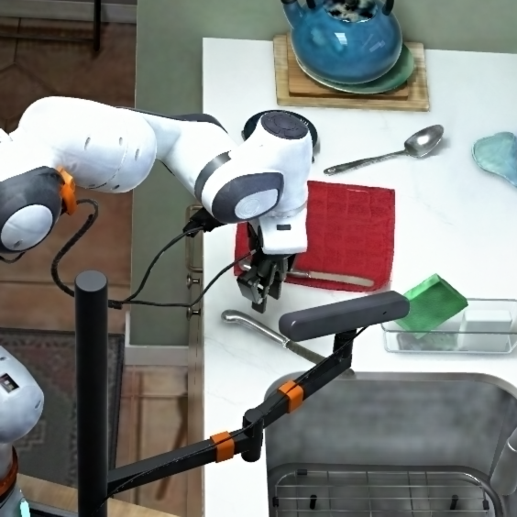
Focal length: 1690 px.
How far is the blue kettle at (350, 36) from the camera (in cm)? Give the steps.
Physical span ~ 20.3 cm
Edge pixels: (290, 36), (402, 36)
Apparent span = 402 - 290 = 112 px
Distance = focal length * physical span / apparent span = 1690 * 20.3 / 112 = 306.3 cm
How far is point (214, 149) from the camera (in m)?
2.37
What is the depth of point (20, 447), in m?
3.57
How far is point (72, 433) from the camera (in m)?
3.62
